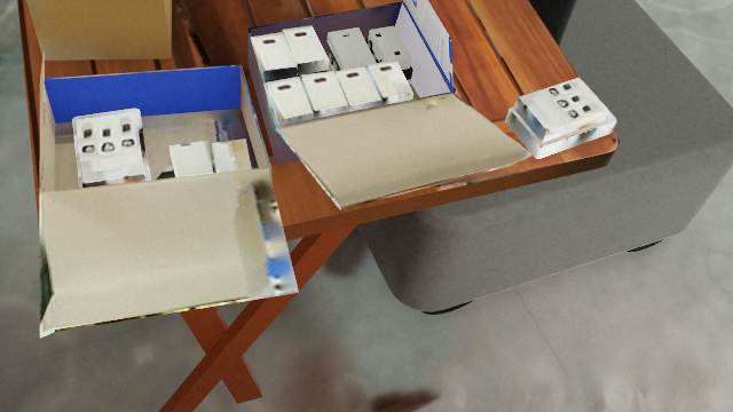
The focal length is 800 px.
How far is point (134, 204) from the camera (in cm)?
47.9
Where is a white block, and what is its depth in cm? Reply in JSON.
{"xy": [291, 97], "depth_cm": 54.9}
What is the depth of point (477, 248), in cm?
98.5
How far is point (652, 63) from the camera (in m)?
1.15
